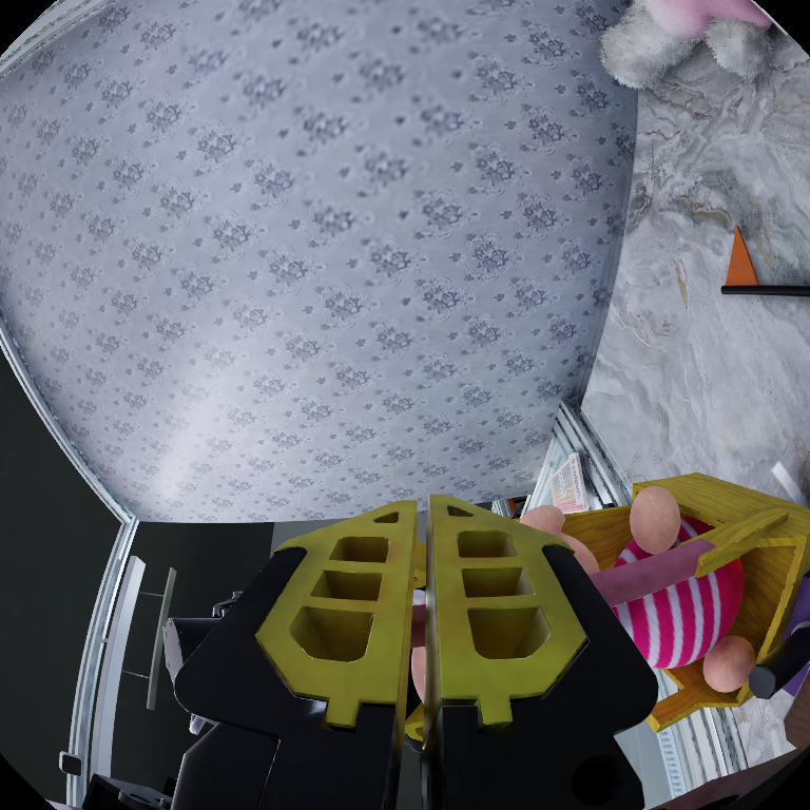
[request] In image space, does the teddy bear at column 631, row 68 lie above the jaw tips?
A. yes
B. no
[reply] A
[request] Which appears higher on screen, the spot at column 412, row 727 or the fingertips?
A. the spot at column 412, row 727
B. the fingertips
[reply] B
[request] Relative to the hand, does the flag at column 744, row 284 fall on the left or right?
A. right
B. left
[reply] A
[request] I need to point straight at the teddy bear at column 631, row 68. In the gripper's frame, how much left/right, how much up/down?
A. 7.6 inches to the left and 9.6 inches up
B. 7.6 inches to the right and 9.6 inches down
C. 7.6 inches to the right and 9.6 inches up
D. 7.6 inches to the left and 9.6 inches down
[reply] C
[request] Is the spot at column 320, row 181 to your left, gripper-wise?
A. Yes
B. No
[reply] A
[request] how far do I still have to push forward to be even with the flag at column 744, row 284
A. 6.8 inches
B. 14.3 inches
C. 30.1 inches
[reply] A
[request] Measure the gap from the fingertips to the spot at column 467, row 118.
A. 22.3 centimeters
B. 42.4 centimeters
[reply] B
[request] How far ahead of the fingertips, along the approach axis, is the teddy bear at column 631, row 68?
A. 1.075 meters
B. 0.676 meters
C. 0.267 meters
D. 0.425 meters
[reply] C
